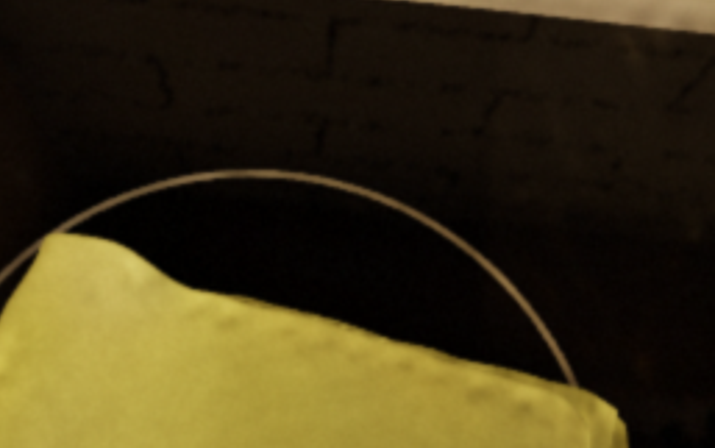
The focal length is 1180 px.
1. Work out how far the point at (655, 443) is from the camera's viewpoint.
Close to 176mm.
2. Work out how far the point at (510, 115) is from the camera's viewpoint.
Close to 188mm.
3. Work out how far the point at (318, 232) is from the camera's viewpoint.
Close to 181mm.
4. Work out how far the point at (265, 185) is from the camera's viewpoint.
Close to 182mm.
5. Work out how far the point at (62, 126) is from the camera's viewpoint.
Close to 182mm.
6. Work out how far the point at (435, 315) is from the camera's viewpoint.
Close to 179mm.
